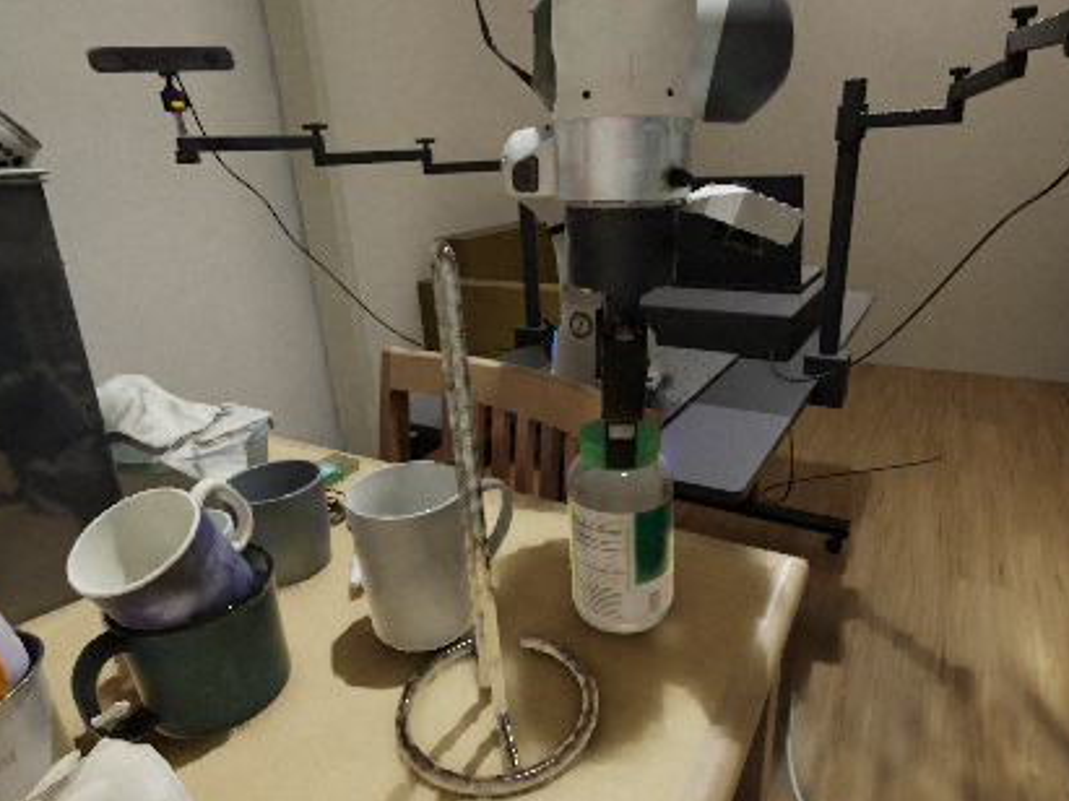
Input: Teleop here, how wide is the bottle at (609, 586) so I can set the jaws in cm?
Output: 7.7 cm
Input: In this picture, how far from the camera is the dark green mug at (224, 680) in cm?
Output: 43.1 cm
